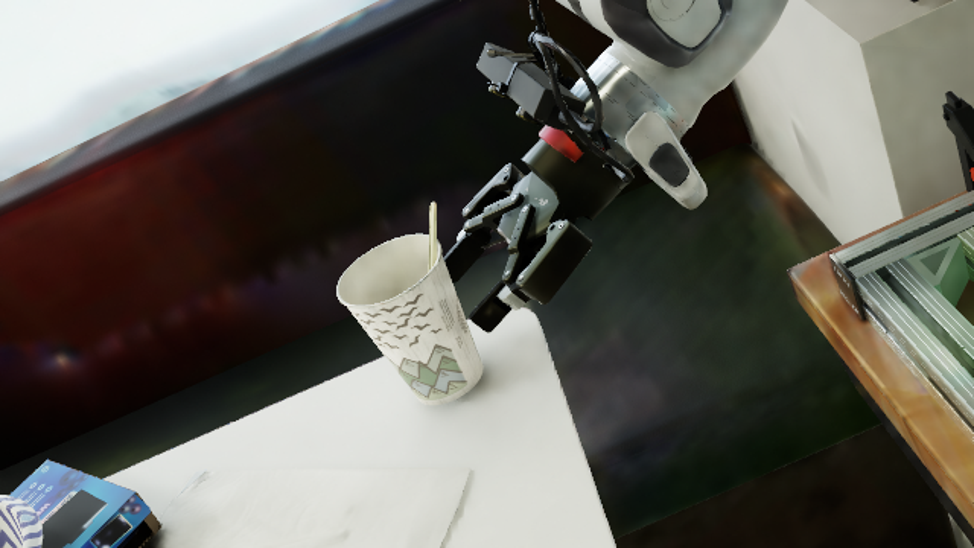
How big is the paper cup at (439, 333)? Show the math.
Actual span ≈ 13.3 cm
Opposite edges: (371, 249), (477, 381)
Span in the image = √((477 - 371)² + (381 - 249)²) = 169 px
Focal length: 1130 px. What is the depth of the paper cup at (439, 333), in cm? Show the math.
Distance from the camera = focal length · actual span / span in the image = 1130 · 13.3 / 169 = 88.9 cm
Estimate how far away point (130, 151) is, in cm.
149.2
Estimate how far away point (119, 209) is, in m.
1.496
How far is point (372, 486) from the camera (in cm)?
84.4
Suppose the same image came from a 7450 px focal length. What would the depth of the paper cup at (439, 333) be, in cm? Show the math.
Distance from the camera = focal length · actual span / span in the image = 7450 · 13.3 / 169 = 586.3 cm
